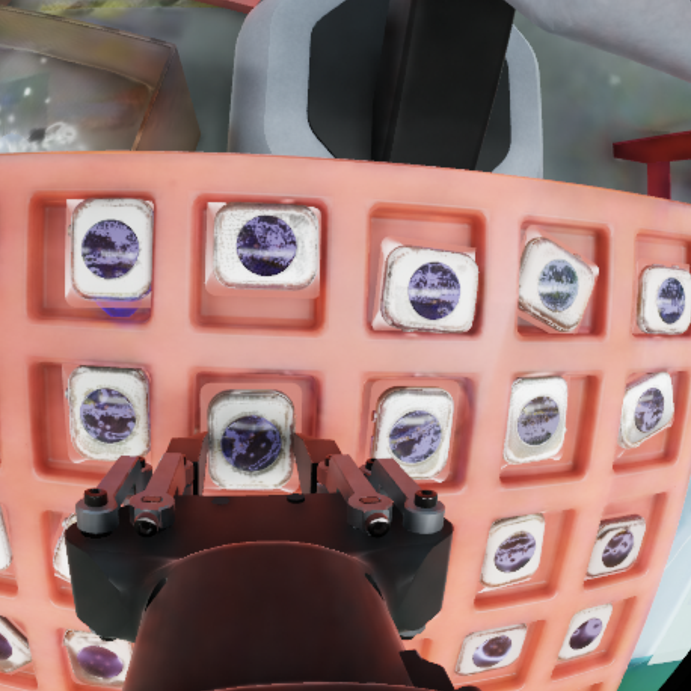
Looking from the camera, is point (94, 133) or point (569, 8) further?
point (94, 133)

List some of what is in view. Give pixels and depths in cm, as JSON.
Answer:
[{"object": "watch", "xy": [234, 460], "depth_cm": 22.4}]

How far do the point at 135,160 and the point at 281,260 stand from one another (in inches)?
2.99

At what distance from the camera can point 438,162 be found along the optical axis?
0.641 m

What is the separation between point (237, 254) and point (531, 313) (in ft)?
0.472

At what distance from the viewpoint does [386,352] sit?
0.234m

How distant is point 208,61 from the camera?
0.904 meters

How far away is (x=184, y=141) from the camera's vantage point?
2.585 ft

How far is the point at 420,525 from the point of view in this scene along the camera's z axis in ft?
0.393

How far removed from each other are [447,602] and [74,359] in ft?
0.735

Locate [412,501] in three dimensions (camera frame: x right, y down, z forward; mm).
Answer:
(17, 38, 126)

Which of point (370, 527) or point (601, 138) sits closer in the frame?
point (370, 527)

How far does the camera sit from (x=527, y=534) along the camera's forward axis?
26.9cm

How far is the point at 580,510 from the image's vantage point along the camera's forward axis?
0.272m

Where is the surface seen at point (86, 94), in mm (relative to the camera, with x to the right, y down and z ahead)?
(-364, -360, 635)

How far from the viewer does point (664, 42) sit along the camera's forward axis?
215 mm

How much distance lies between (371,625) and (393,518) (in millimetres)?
56

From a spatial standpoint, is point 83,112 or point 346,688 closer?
point 346,688
